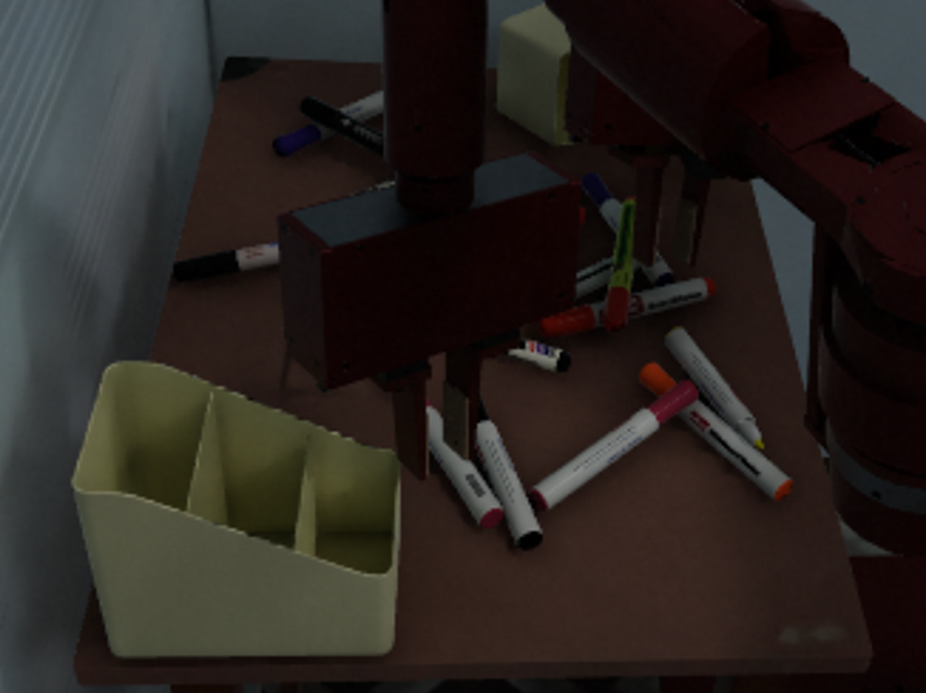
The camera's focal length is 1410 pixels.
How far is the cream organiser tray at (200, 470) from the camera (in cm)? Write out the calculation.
True size ≈ 13.8 cm
Opposite edges: (235, 392), (235, 656)
Apparent size = 656 - 392 = 264 px
Depth = focal length * true size / apparent size = 1410 * 13.8 / 264 = 73.7 cm
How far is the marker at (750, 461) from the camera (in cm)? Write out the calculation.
True size ≈ 8.7 cm
Opposite edges: (687, 406), (787, 493)
Apparent size = sqrt((787 - 687)^2 + (493 - 406)^2) = 133 px
Depth = focal length * true size / apparent size = 1410 * 8.7 / 133 = 92.2 cm
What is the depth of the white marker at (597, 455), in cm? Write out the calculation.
True size ≈ 9.5 cm
Opposite edges: (534, 503), (654, 414)
Apparent size = sqrt((654 - 534)^2 + (503 - 414)^2) = 149 px
Depth = focal length * true size / apparent size = 1410 * 9.5 / 149 = 89.9 cm
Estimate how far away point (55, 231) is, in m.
0.87
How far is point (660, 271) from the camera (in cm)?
101.1
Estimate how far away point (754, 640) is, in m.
0.79
